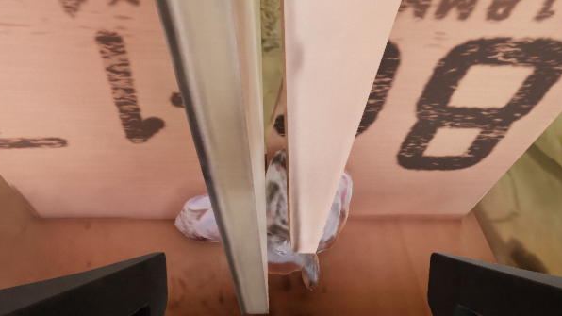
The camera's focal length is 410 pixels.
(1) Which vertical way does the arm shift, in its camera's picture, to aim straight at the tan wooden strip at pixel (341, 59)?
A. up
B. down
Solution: A.
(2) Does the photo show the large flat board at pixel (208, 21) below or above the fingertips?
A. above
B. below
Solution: A.
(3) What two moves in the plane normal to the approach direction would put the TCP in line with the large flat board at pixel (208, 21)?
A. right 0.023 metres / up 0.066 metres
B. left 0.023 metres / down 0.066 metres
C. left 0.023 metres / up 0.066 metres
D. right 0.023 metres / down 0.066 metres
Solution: C.
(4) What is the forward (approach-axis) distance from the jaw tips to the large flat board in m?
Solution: 0.009 metres
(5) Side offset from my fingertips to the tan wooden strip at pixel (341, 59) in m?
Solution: right 0.011 metres
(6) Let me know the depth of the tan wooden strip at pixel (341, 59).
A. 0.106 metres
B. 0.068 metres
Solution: A.
